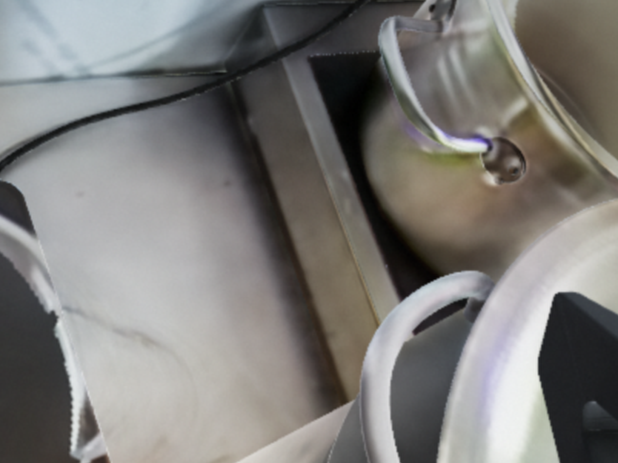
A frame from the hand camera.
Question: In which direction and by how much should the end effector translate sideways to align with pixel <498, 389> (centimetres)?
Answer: Right: 8.2 centimetres

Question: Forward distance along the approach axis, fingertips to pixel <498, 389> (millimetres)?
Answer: Roughly 95 millimetres

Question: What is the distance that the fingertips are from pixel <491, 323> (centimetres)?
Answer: Roughly 17.1 centimetres

